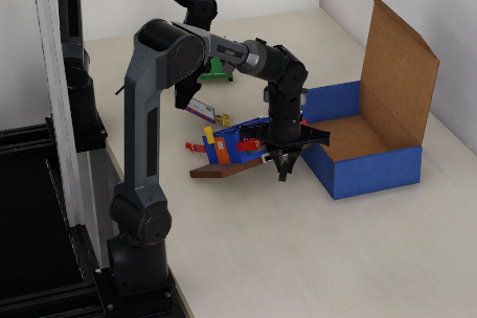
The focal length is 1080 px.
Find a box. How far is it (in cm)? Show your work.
Location: (391, 75)
Endpoints: (351, 196), (384, 3)
Apparent span = sqrt((384 - 351)^2 + (196 - 3)^2) = 196 px
True span: about 40.5 cm
Depth = focal length * true span / apparent span = 1080 * 40.5 / 196 = 223.2 cm
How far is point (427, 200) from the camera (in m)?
2.072
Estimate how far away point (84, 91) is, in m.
2.208
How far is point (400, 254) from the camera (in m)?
1.919
